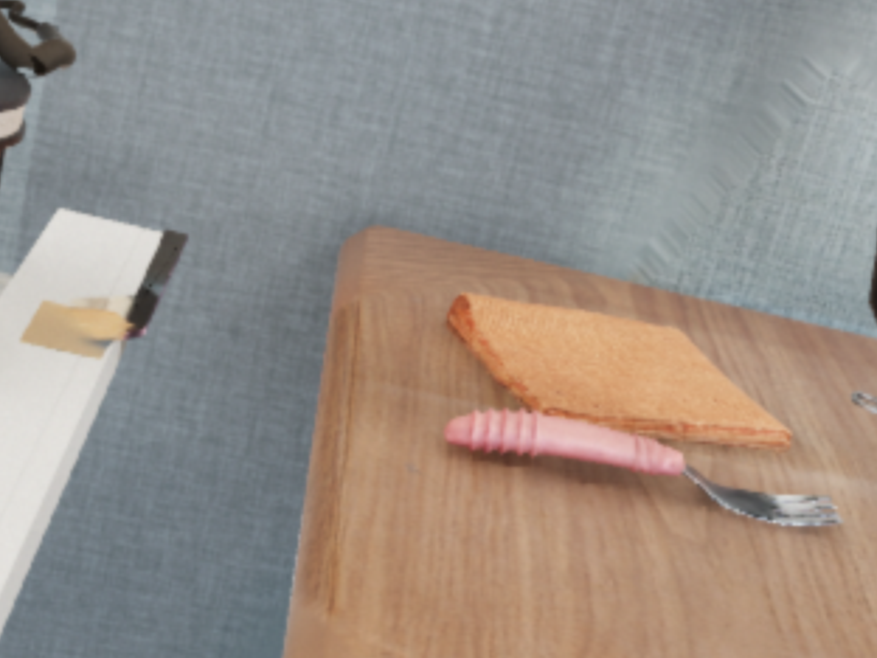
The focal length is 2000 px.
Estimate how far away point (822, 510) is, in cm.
70.2
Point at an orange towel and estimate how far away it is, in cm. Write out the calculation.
Position in the image: (597, 364)
Opposite edges: (458, 342), (755, 402)
Size in the image = √((755 − 458)² + (402 − 342)²) = 303 px
Actual size ≈ 11.7 cm
Distance from the camera = focal length × actual size ÷ size in the image = 2000 × 11.7 ÷ 303 = 77.2 cm
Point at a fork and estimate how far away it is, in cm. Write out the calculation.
Position in the image: (462, 434)
Opposite edges: (452, 419), (833, 508)
Size in the image = √((833 − 452)² + (508 − 419)²) = 391 px
Actual size ≈ 13.5 cm
Distance from the camera = focal length × actual size ÷ size in the image = 2000 × 13.5 ÷ 391 = 69.1 cm
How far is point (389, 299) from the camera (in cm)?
79.8
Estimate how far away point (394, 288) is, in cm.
81.4
